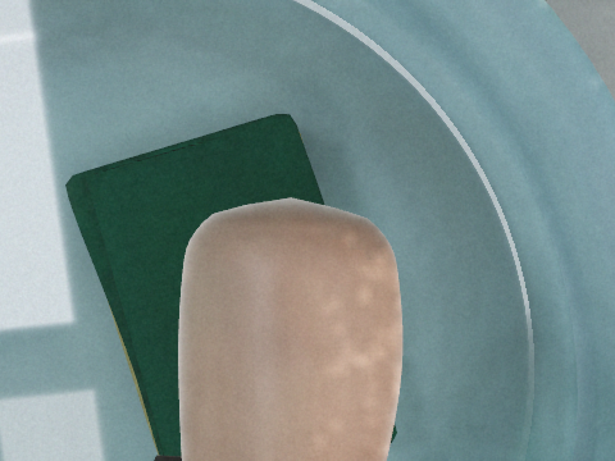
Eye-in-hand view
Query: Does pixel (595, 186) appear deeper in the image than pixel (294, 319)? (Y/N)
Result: Y
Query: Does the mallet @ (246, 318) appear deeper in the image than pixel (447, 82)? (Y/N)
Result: N
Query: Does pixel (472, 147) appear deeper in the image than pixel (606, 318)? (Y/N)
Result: Y
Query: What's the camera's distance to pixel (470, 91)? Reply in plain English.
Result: Around 207 millimetres.
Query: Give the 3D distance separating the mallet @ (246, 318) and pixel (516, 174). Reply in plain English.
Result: They're about 108 millimetres apart.
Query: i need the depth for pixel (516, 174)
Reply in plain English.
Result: It's about 212 millimetres away.
